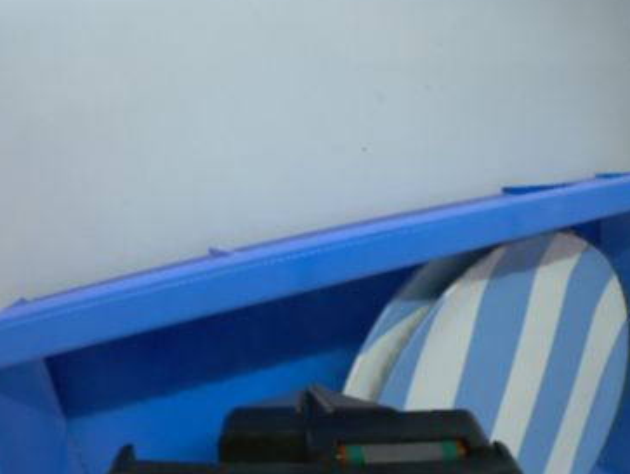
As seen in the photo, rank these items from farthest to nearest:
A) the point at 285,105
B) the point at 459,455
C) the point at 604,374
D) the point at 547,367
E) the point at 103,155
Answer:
the point at 604,374
the point at 547,367
the point at 285,105
the point at 103,155
the point at 459,455

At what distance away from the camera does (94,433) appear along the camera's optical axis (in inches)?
8.43

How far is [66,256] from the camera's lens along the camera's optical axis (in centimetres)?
20.7

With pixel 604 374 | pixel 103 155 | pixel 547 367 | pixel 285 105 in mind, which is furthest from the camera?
pixel 604 374

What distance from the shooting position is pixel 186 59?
21.6 centimetres

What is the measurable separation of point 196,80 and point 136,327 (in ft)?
0.425

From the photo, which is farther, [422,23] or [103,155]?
[422,23]

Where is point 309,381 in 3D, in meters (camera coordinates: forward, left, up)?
(0.251, 0.002, -0.070)

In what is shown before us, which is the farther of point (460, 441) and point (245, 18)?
point (245, 18)

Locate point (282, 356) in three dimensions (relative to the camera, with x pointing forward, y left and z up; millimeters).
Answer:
(244, 15, -56)

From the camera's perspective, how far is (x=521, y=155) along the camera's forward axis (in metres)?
0.289

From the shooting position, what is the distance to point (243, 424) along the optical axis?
0.127 m

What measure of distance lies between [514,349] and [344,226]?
0.331 feet

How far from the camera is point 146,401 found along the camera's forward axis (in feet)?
0.728

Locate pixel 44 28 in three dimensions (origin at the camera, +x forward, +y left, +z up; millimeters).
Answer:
(192, 110, 90)

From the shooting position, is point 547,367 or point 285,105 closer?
point 285,105

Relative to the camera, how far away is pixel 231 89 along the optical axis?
0.739 ft

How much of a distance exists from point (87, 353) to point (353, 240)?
13.4 cm

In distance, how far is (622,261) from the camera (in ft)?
0.996

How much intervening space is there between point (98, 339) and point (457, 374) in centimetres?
15.9

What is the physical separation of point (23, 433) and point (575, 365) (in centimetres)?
27.2

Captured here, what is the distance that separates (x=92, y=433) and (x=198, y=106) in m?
0.152

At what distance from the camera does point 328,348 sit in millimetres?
253
